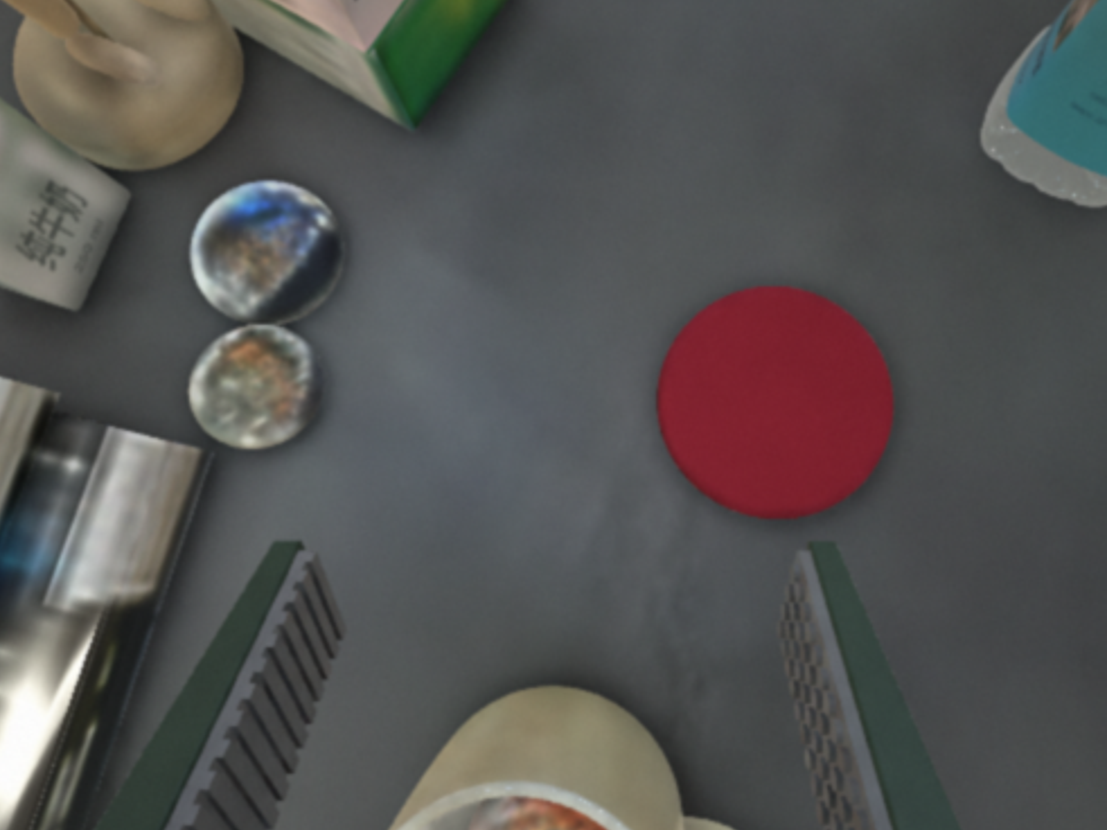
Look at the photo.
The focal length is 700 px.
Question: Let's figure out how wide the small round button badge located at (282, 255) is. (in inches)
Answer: 2.3

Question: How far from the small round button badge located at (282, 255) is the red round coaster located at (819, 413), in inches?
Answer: 8.4

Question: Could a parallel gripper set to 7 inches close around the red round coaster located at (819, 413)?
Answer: yes

